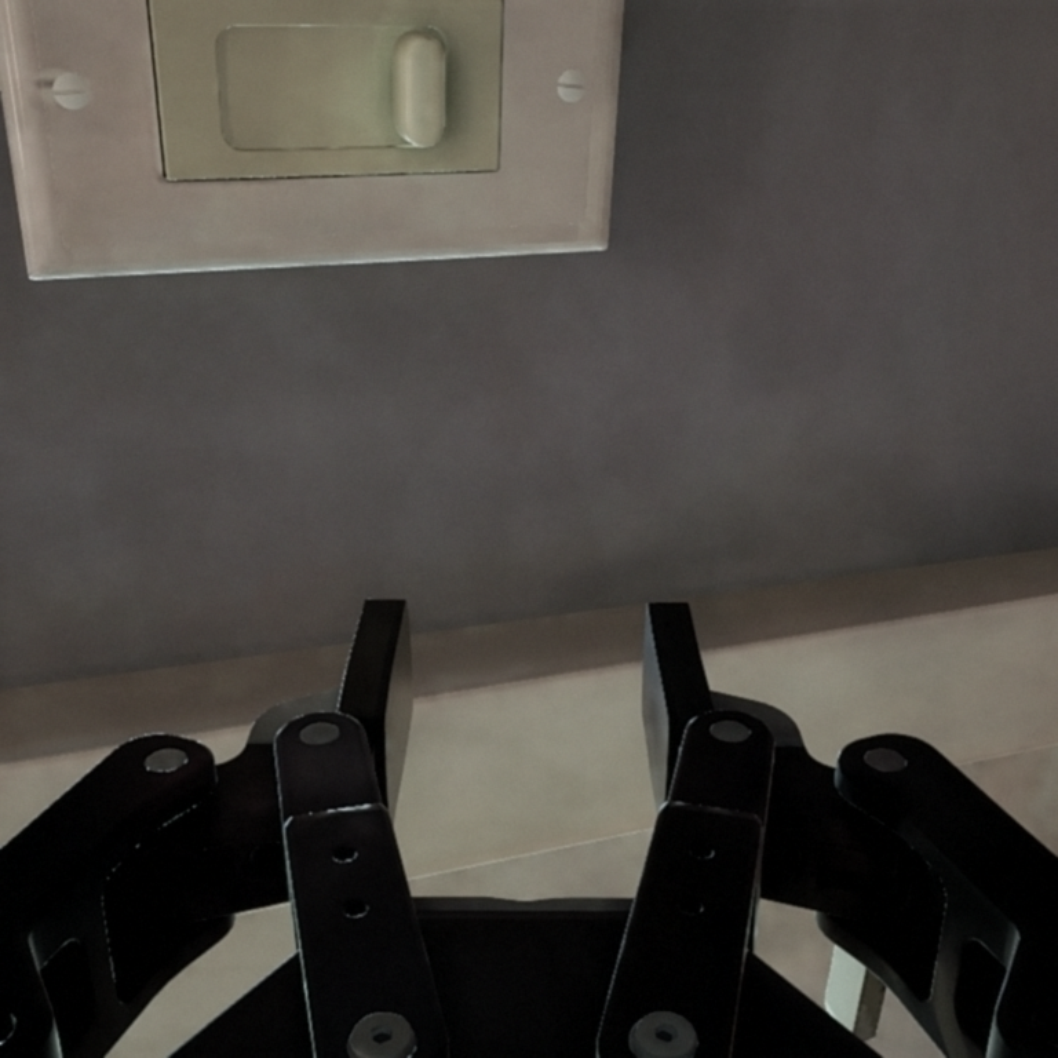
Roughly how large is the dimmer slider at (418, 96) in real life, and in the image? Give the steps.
Actual span ≈ 2.1 cm
Edge pixels: (418, 30), (418, 145)
Apparent span = 145 − 30 = 115 px
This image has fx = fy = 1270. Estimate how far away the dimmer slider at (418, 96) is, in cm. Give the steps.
Distance from the camera = focal length × actual span / apparent span = 1270 × 2.1 / 115 = 23.2 cm
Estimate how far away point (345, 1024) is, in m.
0.12
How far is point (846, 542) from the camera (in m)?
0.35
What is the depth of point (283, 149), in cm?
24.7
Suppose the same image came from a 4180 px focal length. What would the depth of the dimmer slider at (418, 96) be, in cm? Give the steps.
Distance from the camera = focal length × actual span / apparent span = 4180 × 2.1 / 115 = 76.3 cm
